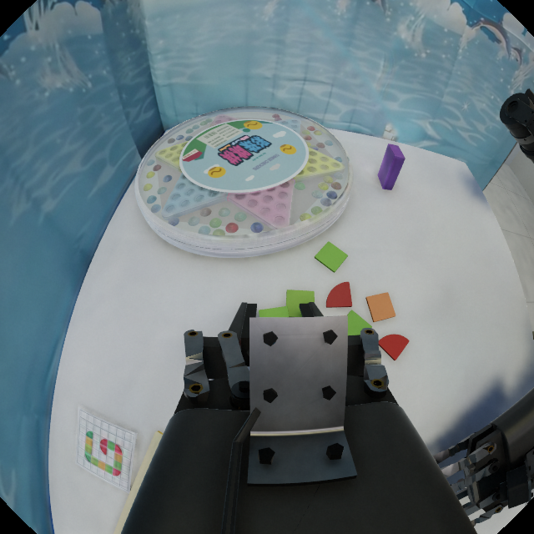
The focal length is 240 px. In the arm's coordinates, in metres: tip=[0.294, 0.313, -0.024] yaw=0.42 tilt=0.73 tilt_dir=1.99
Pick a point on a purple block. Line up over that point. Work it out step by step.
Purple block: at (393, 163)
Going straight down, the gripper lands at: (277, 322)
Offset right in the picture: about 0.150 m
Offset up in the picture: about 0.182 m
Picture right, in the arm's axes = (cos(yaw), sin(yaw)) = (cos(0.42), sin(0.42)) = (0.913, 0.408)
Picture up, in the arm's axes = (-sin(yaw), cos(yaw)) = (-0.408, 0.913)
Move = offset right * picture right + offset up * picture up = 0.150 * (0.913, 0.408) + 0.182 * (-0.408, 0.913) = (0.063, 0.227) m
Goal = tip + move = (0.294, 0.313) + (0.063, 0.227) = (0.357, 0.540) m
Distance to move = sqrt(0.063^2 + 0.227^2) = 0.236 m
Lined up to begin with (within 0.02 m)? 0.236 >= 0.02, so no
